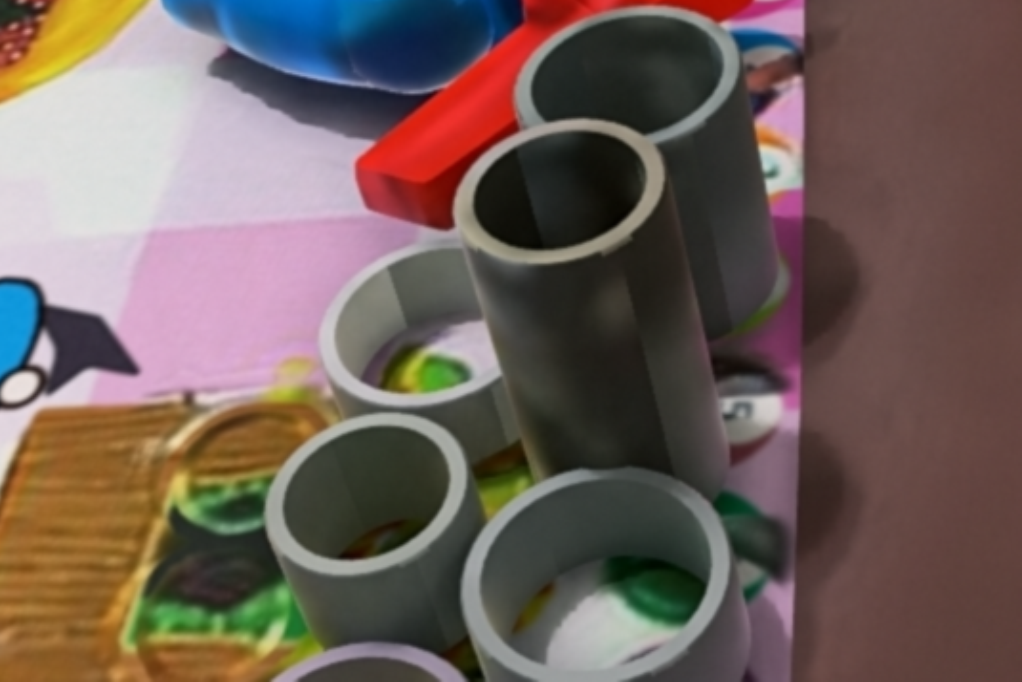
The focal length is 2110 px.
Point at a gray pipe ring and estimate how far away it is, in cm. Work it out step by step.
Position in the image: (413, 593)
Endpoints: (369, 641), (381, 412)
Size in pixels = sqrt((381 - 369)**2 + (641 - 412)**2) = 229 px
True size ~ 2.7 cm
Distance = focal length * true size / size in pixels = 2110 * 2.7 / 229 = 24.9 cm
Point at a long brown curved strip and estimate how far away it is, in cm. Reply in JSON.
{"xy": [1000, 123], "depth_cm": 28.4}
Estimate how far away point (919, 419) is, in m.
0.25
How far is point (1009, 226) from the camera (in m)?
0.27
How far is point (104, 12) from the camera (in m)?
0.36
